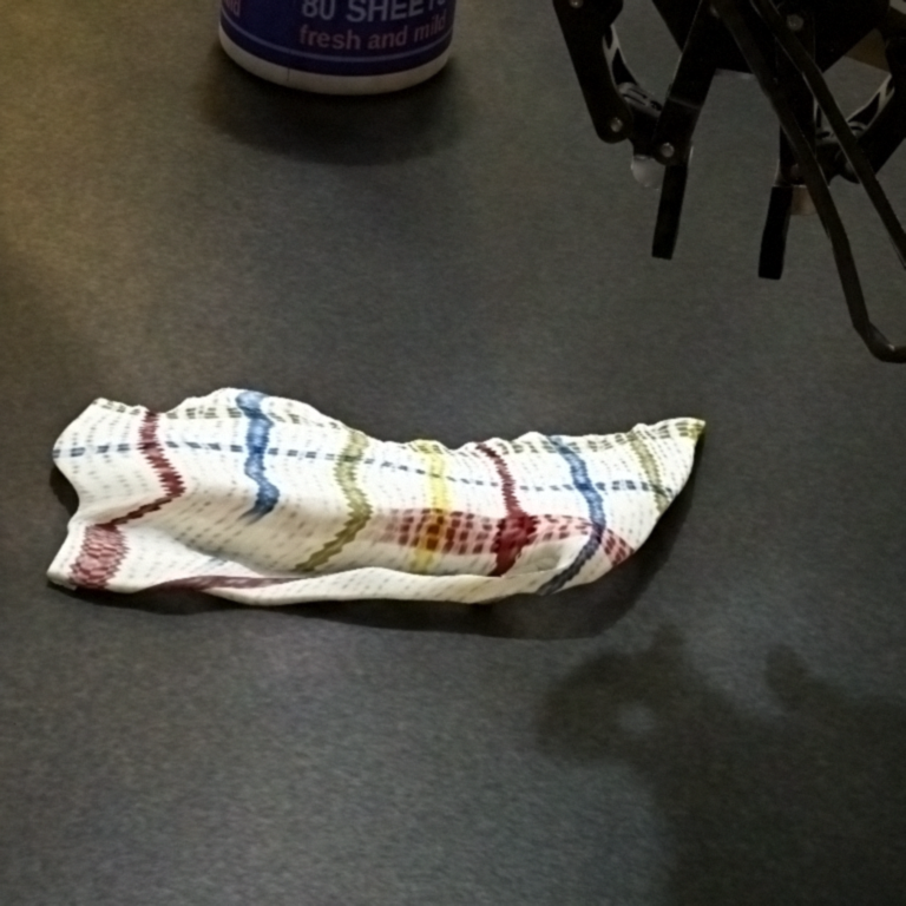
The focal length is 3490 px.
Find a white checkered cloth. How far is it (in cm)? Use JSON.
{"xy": [505, 505], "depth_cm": 125.0}
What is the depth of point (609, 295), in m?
1.44
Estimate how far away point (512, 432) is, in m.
1.34
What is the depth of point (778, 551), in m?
1.28
